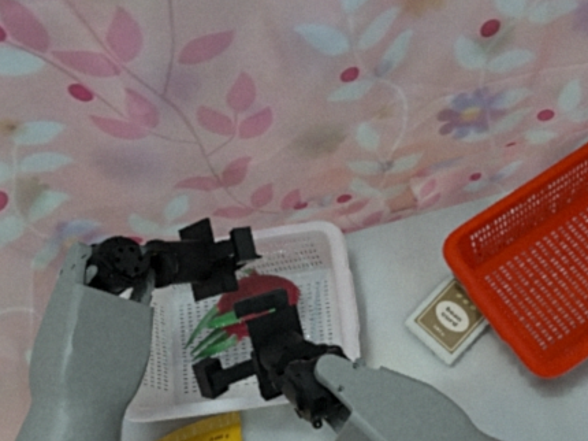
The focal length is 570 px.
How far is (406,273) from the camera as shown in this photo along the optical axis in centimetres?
91.5

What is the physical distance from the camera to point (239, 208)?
2.865ft

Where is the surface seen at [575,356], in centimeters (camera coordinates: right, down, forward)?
(37.9, 18.0, 69.1)

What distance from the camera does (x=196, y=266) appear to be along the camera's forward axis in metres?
0.777

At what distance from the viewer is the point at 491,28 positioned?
66.3cm

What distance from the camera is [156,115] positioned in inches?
26.97

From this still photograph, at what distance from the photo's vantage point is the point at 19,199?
784 mm

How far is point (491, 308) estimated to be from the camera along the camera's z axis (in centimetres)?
75.1

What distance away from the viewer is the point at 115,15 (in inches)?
22.40

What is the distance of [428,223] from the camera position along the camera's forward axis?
939mm
